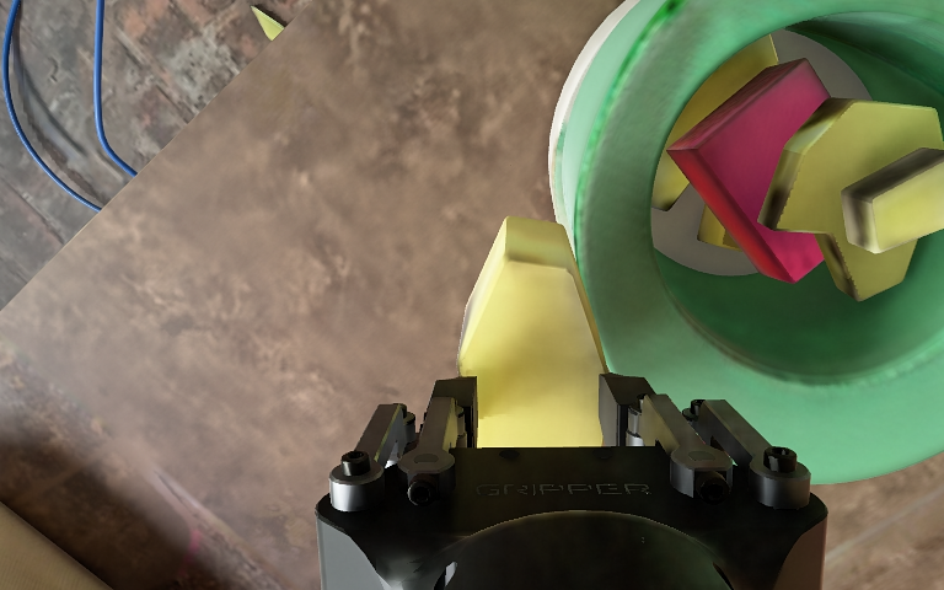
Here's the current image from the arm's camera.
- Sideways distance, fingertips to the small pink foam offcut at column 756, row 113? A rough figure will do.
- right: 11 centimeters
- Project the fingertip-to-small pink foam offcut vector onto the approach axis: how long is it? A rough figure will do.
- around 10 centimeters
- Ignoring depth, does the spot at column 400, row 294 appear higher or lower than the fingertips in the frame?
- higher
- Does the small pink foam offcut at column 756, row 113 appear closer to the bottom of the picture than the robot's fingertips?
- no
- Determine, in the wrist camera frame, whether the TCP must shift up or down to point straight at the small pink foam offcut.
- up
